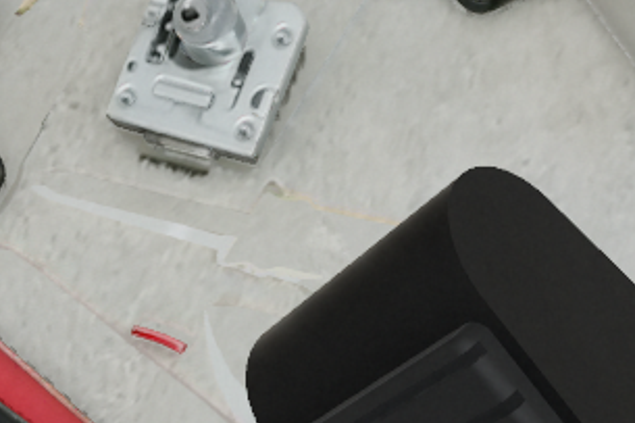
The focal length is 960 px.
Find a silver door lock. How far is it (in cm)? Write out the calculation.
Position in the image: (188, 59)
Edges: (133, 40), (283, 95)
Apparent size = sqrt((283 - 133)^2 + (95 - 40)^2) = 160 px
Physical size ≈ 6.4 cm
Depth = focal length * physical size / apparent size = 960 * 6.4 / 160 = 38.4 cm
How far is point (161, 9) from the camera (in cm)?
38.1
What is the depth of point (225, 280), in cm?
34.5
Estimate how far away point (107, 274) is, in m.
0.346
